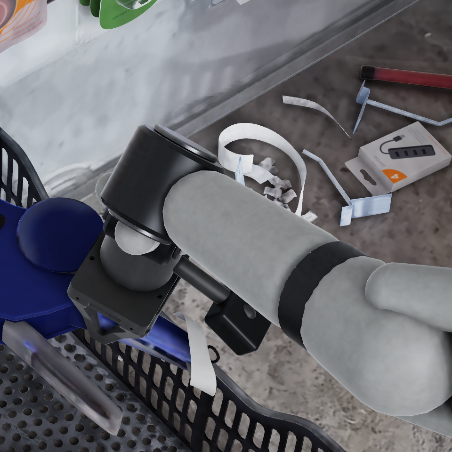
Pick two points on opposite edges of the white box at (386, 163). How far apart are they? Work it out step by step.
Physical size ≈ 10.0 cm
Edge pixels: (357, 178), (437, 140)
Size in the image = sqrt((437 - 357)^2 + (178 - 140)^2) = 89 px
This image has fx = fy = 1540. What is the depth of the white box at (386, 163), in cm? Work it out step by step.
Distance from the camera = focal length * physical size / size in the image = 1540 * 10.0 / 89 = 173.0 cm
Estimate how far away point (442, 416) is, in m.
0.83
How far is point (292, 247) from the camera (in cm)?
86.8
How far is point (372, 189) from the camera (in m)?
1.62
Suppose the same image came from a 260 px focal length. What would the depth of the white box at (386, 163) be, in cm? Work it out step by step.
Distance from the camera = focal length * physical size / size in the image = 260 * 10.0 / 89 = 29.2 cm
